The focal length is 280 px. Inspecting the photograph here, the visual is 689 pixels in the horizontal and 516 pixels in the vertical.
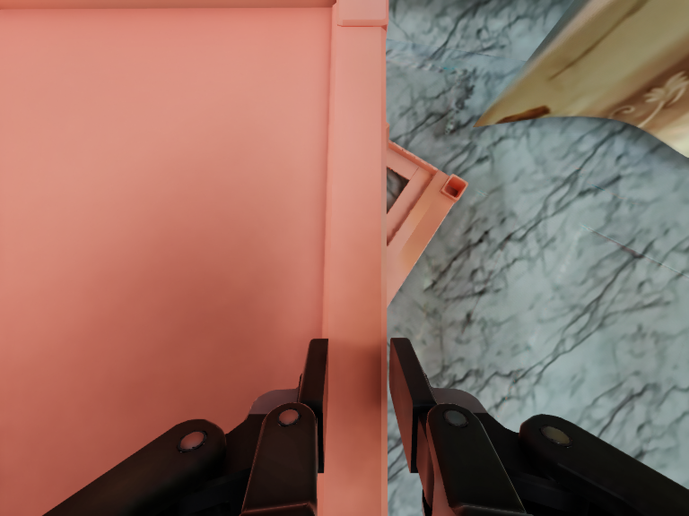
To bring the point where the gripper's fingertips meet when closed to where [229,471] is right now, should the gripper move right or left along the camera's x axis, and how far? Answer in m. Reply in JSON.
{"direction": "left", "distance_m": 0.028}

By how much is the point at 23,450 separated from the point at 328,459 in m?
0.118

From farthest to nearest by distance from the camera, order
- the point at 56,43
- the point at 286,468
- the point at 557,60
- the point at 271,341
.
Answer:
the point at 557,60 > the point at 56,43 > the point at 271,341 > the point at 286,468

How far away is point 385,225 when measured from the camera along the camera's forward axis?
11.2 centimetres

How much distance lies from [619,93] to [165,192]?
1.400ft

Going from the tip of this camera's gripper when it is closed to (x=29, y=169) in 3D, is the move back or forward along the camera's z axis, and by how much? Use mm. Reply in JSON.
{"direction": "forward", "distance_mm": 18}

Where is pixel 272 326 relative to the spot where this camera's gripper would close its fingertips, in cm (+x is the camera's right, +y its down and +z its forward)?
(-3.5, -1.3, 0.5)

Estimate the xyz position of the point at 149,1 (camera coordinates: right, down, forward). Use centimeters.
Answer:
(-9.4, -12.4, 13.3)

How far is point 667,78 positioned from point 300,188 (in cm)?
38.5

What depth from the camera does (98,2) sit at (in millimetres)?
134

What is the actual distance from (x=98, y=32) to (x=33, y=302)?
0.131 m

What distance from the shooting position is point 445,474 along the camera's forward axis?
4.9 centimetres

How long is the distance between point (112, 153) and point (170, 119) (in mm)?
30

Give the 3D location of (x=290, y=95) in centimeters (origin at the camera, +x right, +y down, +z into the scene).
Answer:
(-2.5, -7.5, 12.8)

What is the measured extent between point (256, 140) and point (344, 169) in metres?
0.044

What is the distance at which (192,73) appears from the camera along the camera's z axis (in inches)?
5.14

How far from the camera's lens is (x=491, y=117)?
1.035 feet

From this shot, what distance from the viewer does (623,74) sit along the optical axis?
0.865ft

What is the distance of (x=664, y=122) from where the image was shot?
1.001 feet

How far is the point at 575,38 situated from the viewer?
0.705 feet

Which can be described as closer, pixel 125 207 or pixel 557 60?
pixel 125 207

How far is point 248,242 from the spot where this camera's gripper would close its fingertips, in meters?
0.067

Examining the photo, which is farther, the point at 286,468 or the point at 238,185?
the point at 238,185

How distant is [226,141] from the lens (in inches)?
4.91

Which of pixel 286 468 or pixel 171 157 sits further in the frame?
pixel 171 157

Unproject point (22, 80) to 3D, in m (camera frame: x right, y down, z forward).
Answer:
(-0.154, -0.085, 0.132)

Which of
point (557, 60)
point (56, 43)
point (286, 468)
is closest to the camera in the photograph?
point (286, 468)
